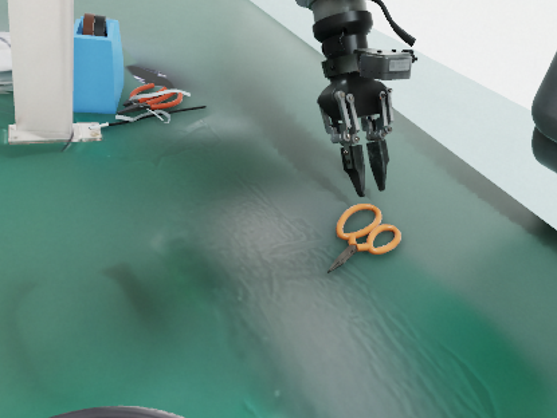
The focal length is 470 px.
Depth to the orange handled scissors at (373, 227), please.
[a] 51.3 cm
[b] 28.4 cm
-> a
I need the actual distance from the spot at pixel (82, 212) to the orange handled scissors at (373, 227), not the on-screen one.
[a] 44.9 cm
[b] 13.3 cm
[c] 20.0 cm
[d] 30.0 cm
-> d
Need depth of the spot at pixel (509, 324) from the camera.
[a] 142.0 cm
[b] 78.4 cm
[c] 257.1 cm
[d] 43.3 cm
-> d
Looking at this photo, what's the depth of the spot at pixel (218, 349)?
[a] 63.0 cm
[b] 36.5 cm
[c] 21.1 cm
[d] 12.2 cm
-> b
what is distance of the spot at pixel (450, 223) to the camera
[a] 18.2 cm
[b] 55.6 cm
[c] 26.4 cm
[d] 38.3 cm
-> b
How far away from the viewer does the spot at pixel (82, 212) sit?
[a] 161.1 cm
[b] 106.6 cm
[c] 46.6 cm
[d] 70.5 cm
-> c
